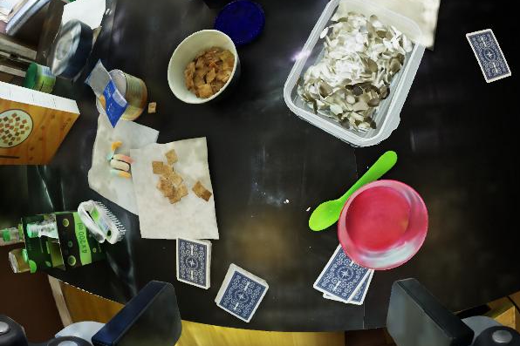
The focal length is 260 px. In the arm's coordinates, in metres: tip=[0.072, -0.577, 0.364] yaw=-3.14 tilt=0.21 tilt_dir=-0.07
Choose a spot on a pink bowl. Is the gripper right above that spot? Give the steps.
Pink bowl: pixel (374, 225)
Going straight down, the gripper lands at: (324, 197)
Offset right in the picture ~ 0.074 m
Offset up in the picture ~ -0.040 m
Picture right, in the arm's axes = (cos(yaw), sin(yaw)) = (cos(-3.14), sin(-3.14)) = (-1.000, -0.002)
Picture up, in the arm's axes = (-sin(yaw), cos(yaw)) = (0.002, -1.000)
Move = offset right * picture right + offset up * picture up = 0.074 * (-1.000, -0.002) + (-0.040) * (0.002, -1.000) = (-0.074, 0.040) m
New position = tip + move = (0.072, -0.577) + (-0.074, 0.040) = (-0.002, -0.537) m
Length of the move = sqrt((-0.074)**2 + 0.040**2) = 0.084 m
Lined up (within 0.02 m)? 0.084 >= 0.02, so no
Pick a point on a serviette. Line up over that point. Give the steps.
Serviette: pixel (190, 152)
Going straight down, the gripper lands at: (324, 197)
Offset right in the picture ~ -0.212 m
Offset up in the picture ~ 0.066 m
Picture right, in the arm's axes = (cos(yaw), sin(yaw)) = (cos(-3.14), sin(-3.14)) = (-1.000, -0.002)
Picture up, in the arm's axes = (-sin(yaw), cos(yaw)) = (0.002, -1.000)
Move = offset right * picture right + offset up * picture up = -0.212 * (-1.000, -0.002) + 0.066 * (0.002, -1.000) = (0.212, -0.066) m
New position = tip + move = (0.072, -0.577) + (0.212, -0.066) = (0.284, -0.643) m
Length of the move = sqrt(0.212**2 + (-0.066)**2) = 0.222 m
Lined up before the move (within 0.02 m)? 0.222 >= 0.02, so no
